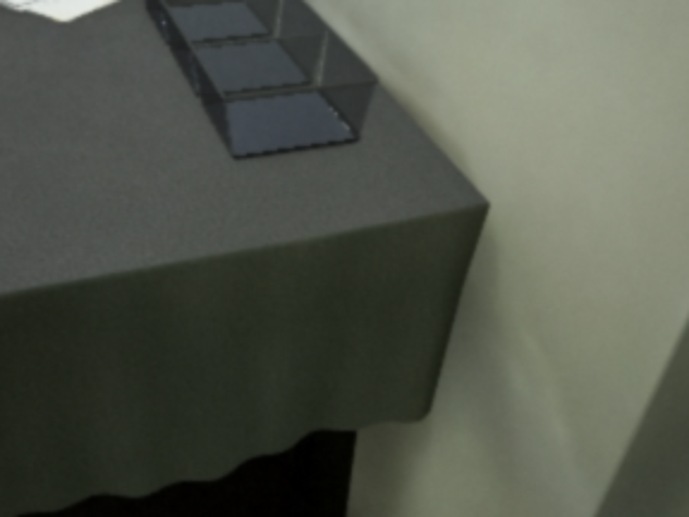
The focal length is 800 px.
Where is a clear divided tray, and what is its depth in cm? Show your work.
Pixel: (295, 84)
Endpoints: (187, 81), (313, 7)
Size in the image = sqrt((313 - 187)**2 + (81 - 7)**2) = 146 px
True size ~ 12.9 cm
Depth = focal length * true size / size in the image = 800 * 12.9 / 146 = 70.7 cm
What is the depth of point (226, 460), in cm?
66.9
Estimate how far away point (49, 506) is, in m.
0.64
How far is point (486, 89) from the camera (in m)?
0.56
